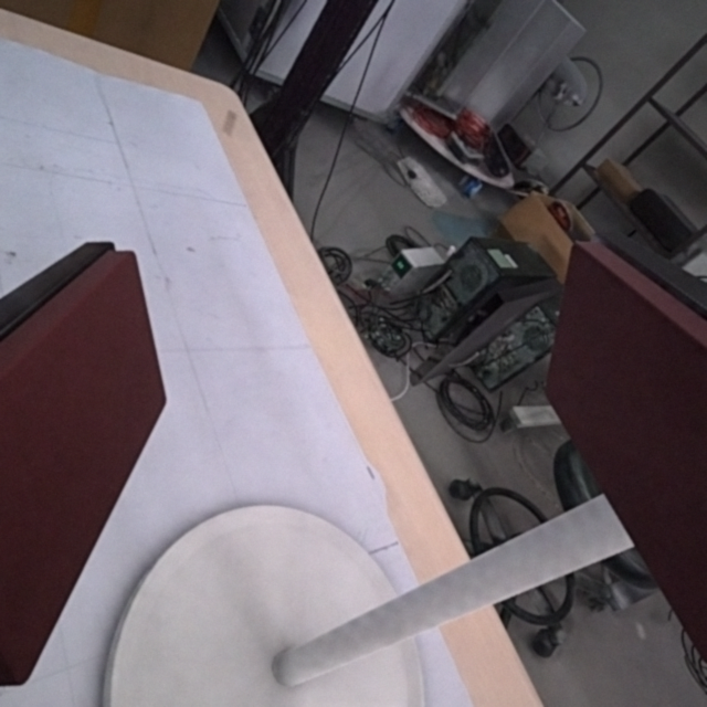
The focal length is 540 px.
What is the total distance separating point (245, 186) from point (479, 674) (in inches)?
22.70

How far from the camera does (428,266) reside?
73.23 inches

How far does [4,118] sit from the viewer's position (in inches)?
19.37

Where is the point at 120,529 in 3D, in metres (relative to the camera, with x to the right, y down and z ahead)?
(-0.145, 0.110, 0.339)

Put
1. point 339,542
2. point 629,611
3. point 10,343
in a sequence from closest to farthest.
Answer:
point 10,343, point 339,542, point 629,611

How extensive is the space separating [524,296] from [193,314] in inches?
47.76

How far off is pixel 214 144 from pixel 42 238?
285mm

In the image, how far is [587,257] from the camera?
2.56 inches

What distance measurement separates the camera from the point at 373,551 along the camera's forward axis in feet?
1.423

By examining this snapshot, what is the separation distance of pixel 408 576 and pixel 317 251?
1450mm

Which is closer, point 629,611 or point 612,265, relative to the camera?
point 612,265

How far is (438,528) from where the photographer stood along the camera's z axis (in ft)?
1.688

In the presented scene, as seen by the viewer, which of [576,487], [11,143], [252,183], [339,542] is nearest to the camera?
[339,542]

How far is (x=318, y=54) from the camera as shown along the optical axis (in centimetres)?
141.1

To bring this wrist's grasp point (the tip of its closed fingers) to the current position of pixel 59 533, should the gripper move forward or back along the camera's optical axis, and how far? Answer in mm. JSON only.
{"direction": "back", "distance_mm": 25}

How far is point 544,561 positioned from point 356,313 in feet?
5.007

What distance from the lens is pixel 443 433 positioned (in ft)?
5.292

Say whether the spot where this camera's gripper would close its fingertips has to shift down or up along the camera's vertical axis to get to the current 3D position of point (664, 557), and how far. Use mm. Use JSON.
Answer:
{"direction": "down", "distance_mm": 22}

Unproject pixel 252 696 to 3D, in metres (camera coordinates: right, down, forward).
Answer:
(-0.058, 0.197, 0.313)

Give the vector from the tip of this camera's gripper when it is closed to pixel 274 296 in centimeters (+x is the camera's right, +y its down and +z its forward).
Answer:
(-8.0, -5.4, 47.8)

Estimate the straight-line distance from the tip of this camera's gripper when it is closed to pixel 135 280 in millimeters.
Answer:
29

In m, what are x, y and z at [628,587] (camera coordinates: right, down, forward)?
(0.769, 0.654, 1.524)

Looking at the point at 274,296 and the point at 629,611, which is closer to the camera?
the point at 274,296

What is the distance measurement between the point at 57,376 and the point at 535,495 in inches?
70.24

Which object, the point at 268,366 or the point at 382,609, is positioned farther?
the point at 268,366

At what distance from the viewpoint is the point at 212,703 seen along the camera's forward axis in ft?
0.986

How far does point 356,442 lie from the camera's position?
0.494 metres
